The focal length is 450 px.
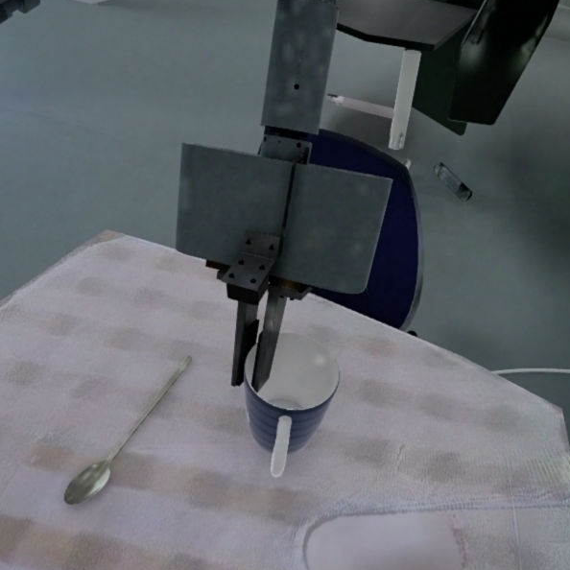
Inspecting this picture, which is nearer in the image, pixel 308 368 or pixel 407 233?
pixel 308 368

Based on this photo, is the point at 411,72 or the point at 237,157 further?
the point at 411,72

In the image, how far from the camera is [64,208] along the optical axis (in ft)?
6.452

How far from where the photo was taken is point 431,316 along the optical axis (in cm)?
173.4

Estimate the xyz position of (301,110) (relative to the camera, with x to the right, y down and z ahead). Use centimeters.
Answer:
(1.1, -11.7, 30.3)

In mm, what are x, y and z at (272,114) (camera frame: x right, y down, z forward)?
(-9, -116, 307)

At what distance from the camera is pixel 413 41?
1.660m

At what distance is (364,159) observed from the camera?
31.49 inches

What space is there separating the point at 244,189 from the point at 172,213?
1797 millimetres

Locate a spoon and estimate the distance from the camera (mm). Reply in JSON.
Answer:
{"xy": [82, 486], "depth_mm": 388}

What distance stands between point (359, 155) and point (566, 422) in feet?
3.977

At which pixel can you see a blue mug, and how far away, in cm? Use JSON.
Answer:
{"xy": [298, 357], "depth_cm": 41.0}

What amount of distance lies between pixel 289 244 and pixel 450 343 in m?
1.471

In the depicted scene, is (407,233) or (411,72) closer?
(407,233)

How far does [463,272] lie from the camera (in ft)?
6.453

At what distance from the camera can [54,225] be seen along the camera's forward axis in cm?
187.6

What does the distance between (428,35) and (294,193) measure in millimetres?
1797

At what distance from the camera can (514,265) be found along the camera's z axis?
2051mm

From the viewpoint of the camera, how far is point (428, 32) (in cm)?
180.7
